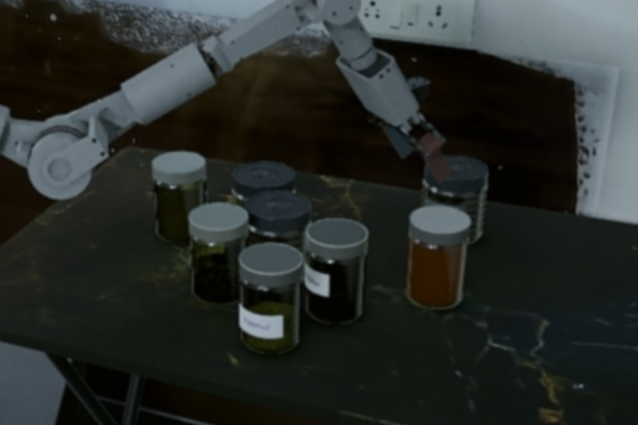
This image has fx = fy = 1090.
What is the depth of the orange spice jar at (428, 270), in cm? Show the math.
Physical span ≈ 7.6 cm
Opposite edges: (406, 269), (465, 274)
Span in pixels = sqrt((465 - 406)^2 + (274 - 269)^2) = 59 px
Distance = focal length * physical span / span in pixels = 1090 * 7.6 / 59 = 140.4 cm
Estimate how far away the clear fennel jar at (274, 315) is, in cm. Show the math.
Physical span ≈ 7.5 cm
Opposite edges: (239, 315), (302, 315)
Span in pixels = 302 - 239 = 63 px
Distance = focal length * physical span / span in pixels = 1090 * 7.5 / 63 = 129.8 cm
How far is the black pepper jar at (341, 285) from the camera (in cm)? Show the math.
Physical span ≈ 7.6 cm
Opposite edges: (305, 285), (366, 286)
Span in pixels = sqrt((366 - 305)^2 + (286 - 285)^2) = 61 px
Distance = focal length * physical span / span in pixels = 1090 * 7.6 / 61 = 135.8 cm
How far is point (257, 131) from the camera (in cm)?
197.6
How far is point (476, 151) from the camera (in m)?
1.83
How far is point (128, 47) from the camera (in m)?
2.01
